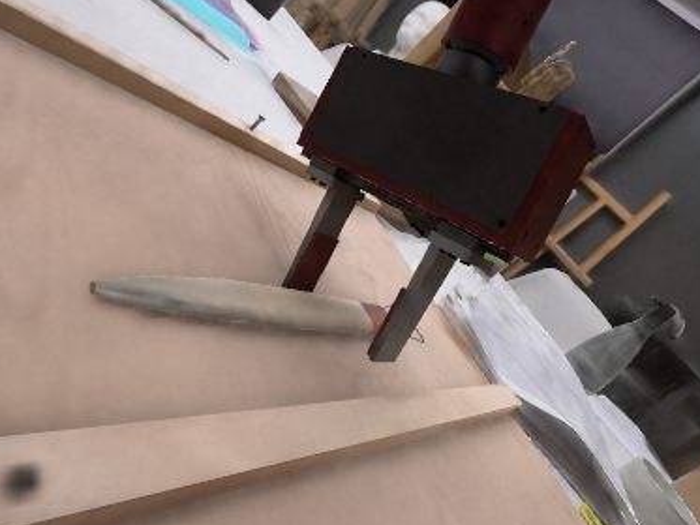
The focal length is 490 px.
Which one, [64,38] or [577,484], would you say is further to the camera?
[577,484]

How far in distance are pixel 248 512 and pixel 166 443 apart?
48 millimetres

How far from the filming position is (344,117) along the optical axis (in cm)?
29.7

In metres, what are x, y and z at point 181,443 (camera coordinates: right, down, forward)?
(-0.053, 0.056, 0.166)

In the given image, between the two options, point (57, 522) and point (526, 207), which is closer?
point (57, 522)

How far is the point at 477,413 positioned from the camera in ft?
1.226

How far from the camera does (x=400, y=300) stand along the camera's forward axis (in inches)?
10.49

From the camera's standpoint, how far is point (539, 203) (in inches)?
9.00

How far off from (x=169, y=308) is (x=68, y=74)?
0.583 feet

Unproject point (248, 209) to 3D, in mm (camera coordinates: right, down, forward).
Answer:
(-72, -40, 353)

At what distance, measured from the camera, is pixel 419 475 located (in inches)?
11.49

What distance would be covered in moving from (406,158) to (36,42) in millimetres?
229

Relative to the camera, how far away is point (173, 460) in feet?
0.525

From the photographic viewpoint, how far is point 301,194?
45.7 cm

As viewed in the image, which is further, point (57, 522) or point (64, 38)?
point (64, 38)

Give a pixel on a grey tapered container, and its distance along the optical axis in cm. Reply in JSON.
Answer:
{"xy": [620, 349], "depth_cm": 88.1}

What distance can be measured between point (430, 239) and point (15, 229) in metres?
0.182

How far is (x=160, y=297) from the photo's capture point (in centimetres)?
21.6

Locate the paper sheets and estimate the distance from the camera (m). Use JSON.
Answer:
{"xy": [526, 344], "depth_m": 0.671}
